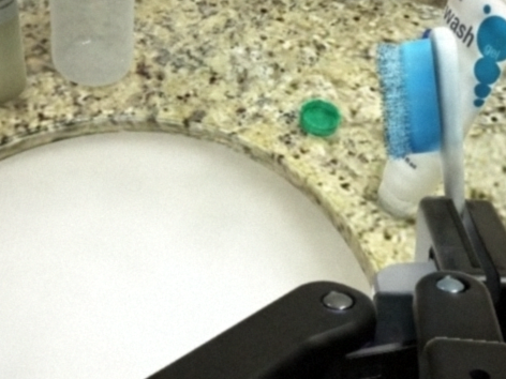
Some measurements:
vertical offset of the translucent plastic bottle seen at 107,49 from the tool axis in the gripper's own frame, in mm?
Down: 40mm.
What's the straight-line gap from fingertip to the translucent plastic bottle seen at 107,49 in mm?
426mm.
